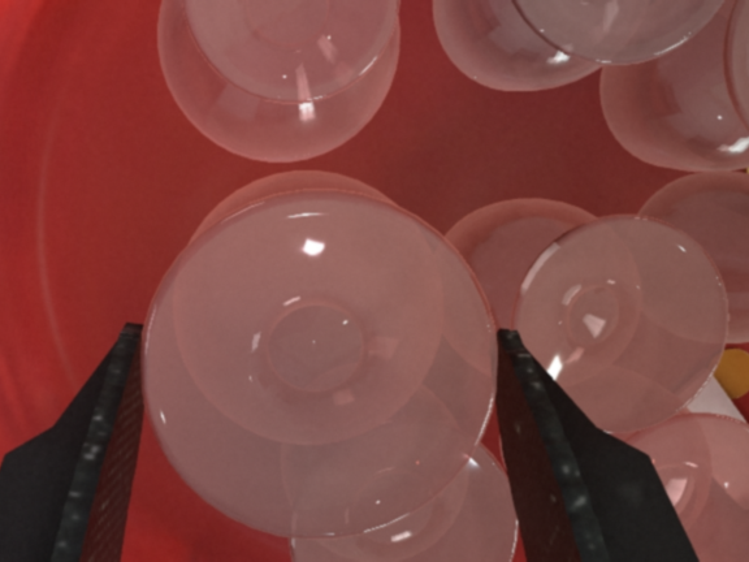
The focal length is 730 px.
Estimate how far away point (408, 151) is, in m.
0.271
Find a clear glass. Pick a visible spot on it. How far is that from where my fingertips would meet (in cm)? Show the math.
Where the fingertips would meet: pixel (316, 328), depth ≈ 13.2 cm
Clear glass: pixel (299, 384), depth ≈ 12.3 cm
Ahead = object depth - fingertip depth = 12.3 - 13.2 = -0.9 cm
Right of the fingertips ≈ -0.3 cm
Down from the fingertips ≈ 0.9 cm
Straight-line distance = sqrt(ahead^2 + right^2 + down^2) = sqrt((-0.9)^2 + (-0.3)^2 + 0.9^2) = 1.3 cm
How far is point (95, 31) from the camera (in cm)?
25.7
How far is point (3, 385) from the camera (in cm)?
25.6
